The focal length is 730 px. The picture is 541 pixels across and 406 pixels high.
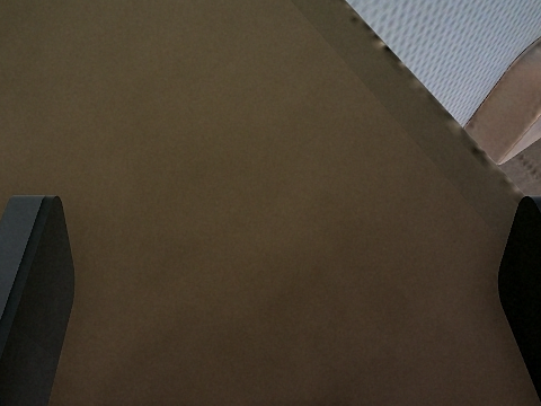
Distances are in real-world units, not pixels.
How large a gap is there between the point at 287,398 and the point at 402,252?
0.125 ft

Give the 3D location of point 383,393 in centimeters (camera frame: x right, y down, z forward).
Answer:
(2.2, 3.7, 14.5)

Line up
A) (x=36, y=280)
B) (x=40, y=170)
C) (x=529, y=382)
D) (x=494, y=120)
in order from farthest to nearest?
(x=494, y=120), (x=40, y=170), (x=529, y=382), (x=36, y=280)

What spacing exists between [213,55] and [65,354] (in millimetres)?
75

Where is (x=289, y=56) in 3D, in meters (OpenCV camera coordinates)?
(0.004, -0.034, 0.170)

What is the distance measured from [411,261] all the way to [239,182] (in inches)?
1.59

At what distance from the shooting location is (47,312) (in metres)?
0.105

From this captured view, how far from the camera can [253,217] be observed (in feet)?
0.518

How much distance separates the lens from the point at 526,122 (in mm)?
708

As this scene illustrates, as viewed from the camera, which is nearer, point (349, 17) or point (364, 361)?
point (364, 361)

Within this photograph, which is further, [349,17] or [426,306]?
[349,17]

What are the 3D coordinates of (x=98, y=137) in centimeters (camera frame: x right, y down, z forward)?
(-3.9, -1.5, 16.6)

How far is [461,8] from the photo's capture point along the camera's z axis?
47.2cm

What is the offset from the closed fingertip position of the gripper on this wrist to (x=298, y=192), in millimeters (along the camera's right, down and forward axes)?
(3, -7, 39)

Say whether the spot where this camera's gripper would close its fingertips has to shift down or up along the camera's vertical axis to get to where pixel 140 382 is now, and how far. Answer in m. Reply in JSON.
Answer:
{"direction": "down", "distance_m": 0.032}

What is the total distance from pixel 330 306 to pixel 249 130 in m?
0.043

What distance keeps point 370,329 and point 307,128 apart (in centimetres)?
4.6

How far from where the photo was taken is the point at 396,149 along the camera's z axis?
16.0cm

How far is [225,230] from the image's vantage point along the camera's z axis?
0.516 ft

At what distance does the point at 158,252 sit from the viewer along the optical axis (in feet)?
0.515

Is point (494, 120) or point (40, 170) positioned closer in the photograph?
point (40, 170)

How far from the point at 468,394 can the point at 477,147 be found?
52 millimetres

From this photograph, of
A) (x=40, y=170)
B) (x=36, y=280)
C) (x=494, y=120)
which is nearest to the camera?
(x=36, y=280)

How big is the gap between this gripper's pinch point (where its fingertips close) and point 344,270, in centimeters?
3.6

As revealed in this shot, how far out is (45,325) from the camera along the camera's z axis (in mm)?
104

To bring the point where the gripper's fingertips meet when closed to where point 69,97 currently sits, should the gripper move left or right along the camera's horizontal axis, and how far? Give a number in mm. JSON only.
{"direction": "left", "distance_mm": 50}

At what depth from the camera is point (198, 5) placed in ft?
0.578
